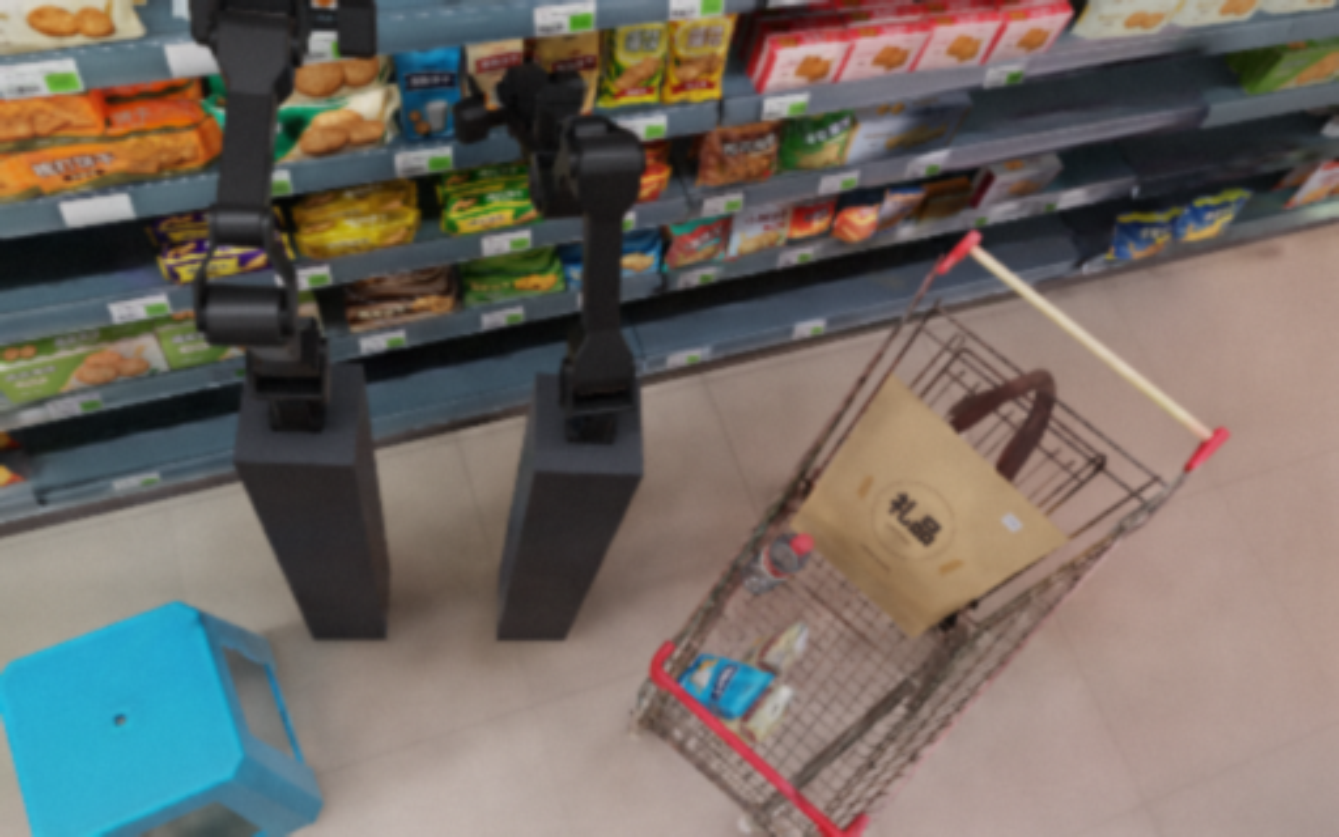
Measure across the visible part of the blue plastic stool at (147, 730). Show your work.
Real span ≈ 30.4 cm
Opposite edges: (112, 622), (177, 818)
Apparent span = √((177 - 112)² + (818 - 622)²) = 206 px
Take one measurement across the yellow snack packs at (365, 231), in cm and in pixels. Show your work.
Real span ≈ 19.2 cm
Opposite edges: (295, 242), (420, 224)
Apparent span = √((420 - 295)² + (242 - 224)²) = 126 px
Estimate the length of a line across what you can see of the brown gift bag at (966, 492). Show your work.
Real span ≈ 36.1 cm
Opposite edges: (870, 405), (1040, 559)
Apparent span = √((1040 - 870)² + (559 - 405)²) = 229 px
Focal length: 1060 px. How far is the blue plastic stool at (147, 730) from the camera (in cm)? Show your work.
Depth = focal length × real span / apparent span = 1060 × 30.4 / 206 = 156.4 cm
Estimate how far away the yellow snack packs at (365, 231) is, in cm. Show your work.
Depth = focal length × real span / apparent span = 1060 × 19.2 / 126 = 161.5 cm
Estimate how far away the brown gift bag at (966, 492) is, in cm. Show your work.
Depth = focal length × real span / apparent span = 1060 × 36.1 / 229 = 167.1 cm
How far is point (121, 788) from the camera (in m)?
1.50
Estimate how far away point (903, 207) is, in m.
2.15
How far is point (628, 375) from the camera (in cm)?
126.5
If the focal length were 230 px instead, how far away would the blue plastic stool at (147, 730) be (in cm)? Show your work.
Depth = focal length × real span / apparent span = 230 × 30.4 / 206 = 33.9 cm
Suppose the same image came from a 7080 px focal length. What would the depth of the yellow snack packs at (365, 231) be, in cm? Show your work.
Depth = focal length × real span / apparent span = 7080 × 19.2 / 126 = 1078.9 cm
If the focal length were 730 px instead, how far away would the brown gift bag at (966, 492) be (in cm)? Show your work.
Depth = focal length × real span / apparent span = 730 × 36.1 / 229 = 115.1 cm
